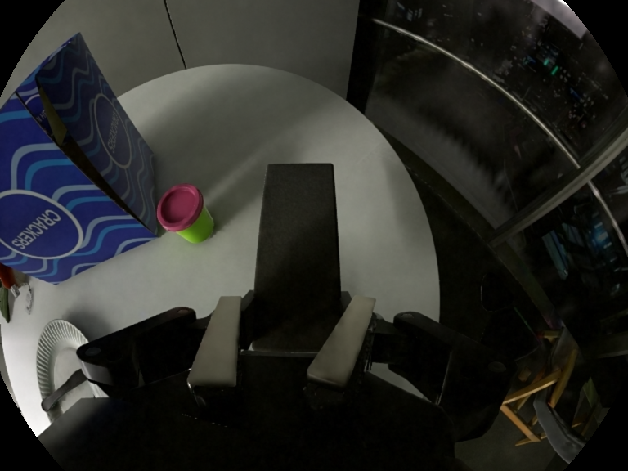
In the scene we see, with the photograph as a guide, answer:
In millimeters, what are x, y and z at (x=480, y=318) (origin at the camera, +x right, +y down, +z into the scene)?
(1087, 542, 1211)

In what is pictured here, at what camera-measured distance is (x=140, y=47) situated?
1.485 ft

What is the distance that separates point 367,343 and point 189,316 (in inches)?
2.89

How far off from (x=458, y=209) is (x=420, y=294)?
63.33 inches

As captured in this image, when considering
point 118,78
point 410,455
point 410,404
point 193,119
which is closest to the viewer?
point 410,455

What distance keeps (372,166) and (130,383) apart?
0.312 metres

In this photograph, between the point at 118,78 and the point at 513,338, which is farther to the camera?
the point at 513,338

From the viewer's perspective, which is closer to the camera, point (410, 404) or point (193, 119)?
point (410, 404)

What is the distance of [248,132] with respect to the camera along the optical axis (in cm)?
31.4

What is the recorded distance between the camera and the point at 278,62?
36.07 inches

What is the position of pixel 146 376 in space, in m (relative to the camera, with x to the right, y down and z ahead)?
(-0.066, 0.055, 0.065)

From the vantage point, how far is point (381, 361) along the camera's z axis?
90 millimetres

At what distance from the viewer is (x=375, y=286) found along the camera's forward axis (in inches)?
9.19

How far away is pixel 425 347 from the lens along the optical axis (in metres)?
0.081

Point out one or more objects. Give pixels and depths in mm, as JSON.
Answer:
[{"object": "chair", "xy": [557, 338], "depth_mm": 788}, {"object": "blue cardboard box", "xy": [105, 196], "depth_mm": 155}, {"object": "dark rectangular block", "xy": [292, 235], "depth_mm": 142}]

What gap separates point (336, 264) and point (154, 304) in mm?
217

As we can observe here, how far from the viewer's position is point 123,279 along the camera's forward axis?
0.224 metres

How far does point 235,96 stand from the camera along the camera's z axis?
0.353 metres
